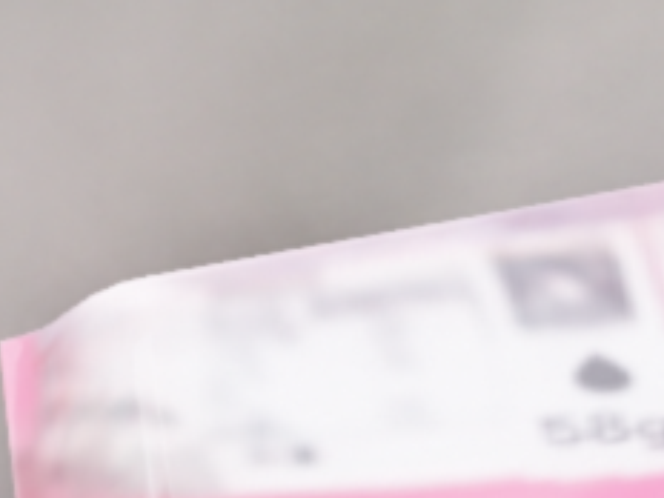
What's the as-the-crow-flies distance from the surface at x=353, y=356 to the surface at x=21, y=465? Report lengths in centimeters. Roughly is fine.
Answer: 3
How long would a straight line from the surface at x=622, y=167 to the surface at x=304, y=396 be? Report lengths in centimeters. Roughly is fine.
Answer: 6
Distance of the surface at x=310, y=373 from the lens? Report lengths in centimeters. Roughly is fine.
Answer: 54
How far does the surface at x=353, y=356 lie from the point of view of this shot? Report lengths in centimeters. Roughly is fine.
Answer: 54
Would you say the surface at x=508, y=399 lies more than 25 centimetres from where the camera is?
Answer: yes
